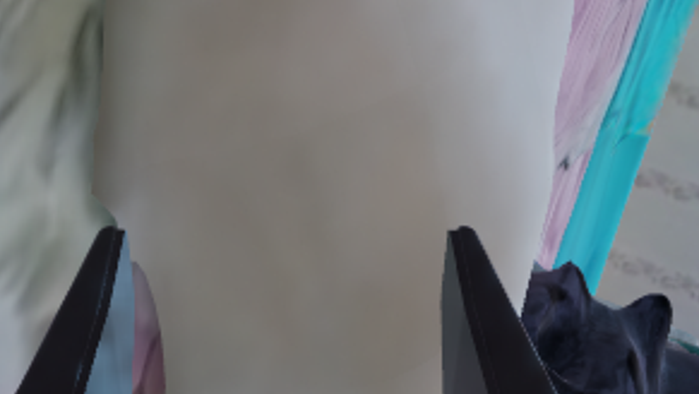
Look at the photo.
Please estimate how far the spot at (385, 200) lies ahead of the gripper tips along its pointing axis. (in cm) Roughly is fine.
9
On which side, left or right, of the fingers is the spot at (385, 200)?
right
